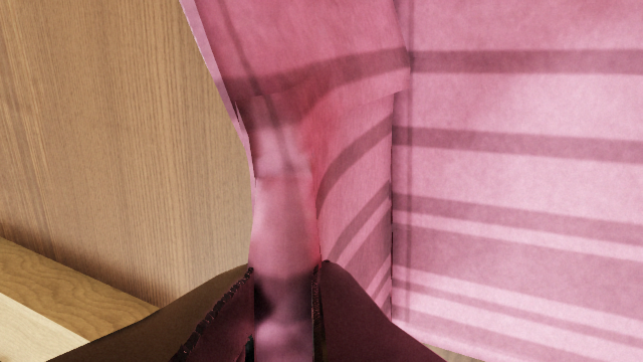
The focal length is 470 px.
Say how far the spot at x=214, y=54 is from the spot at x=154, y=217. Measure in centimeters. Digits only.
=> 21.3
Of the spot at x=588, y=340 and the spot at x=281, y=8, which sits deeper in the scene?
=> spot at x=588, y=340
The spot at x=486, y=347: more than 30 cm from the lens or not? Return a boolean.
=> false
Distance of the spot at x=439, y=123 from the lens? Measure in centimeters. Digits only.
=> 16.4
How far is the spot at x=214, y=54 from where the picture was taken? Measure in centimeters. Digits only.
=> 8.6
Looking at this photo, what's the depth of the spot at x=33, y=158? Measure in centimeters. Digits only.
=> 32.6
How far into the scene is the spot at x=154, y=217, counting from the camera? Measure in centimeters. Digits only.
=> 27.9
